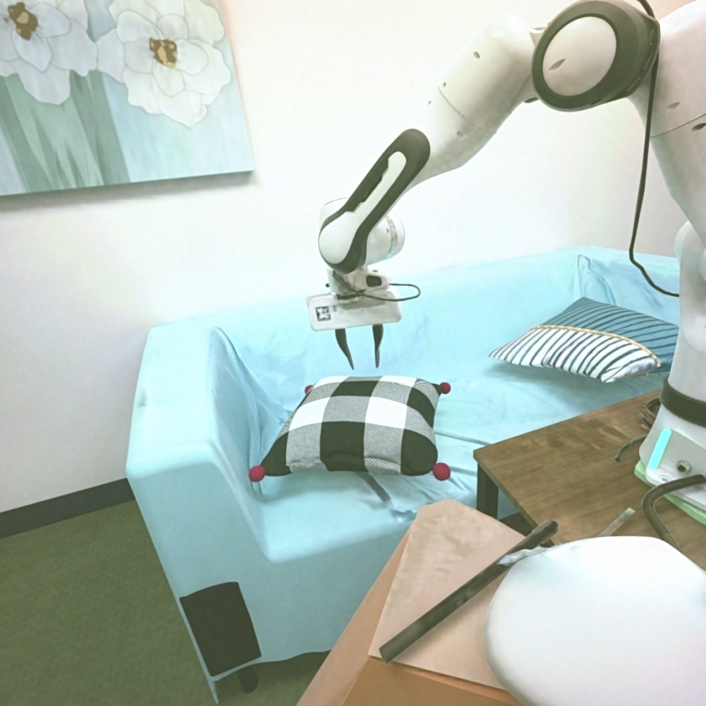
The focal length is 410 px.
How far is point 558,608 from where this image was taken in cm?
35.6

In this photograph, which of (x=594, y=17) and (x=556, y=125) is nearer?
(x=594, y=17)

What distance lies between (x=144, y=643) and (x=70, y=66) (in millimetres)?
1534

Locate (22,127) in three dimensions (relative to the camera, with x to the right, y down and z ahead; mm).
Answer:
(-882, -602, 1087)

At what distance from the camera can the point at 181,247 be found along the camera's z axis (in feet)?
4.42

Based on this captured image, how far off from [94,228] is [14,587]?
114.8 centimetres

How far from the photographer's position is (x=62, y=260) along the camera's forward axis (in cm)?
125.0

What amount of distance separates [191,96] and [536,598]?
1.42 metres

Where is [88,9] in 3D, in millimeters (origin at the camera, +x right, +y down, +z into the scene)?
(-682, -886, 1051)

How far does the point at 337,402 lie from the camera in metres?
0.87

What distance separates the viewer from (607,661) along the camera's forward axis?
327mm

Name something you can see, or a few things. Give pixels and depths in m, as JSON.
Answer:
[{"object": "black rod", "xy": [461, 598], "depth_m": 0.442}]

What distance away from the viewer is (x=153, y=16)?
3.601ft

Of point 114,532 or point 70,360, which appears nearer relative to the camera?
point 70,360

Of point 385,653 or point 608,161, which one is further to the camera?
point 608,161

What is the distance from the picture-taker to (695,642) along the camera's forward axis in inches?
13.36

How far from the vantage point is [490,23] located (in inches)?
20.09

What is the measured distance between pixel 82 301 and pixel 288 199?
747 mm
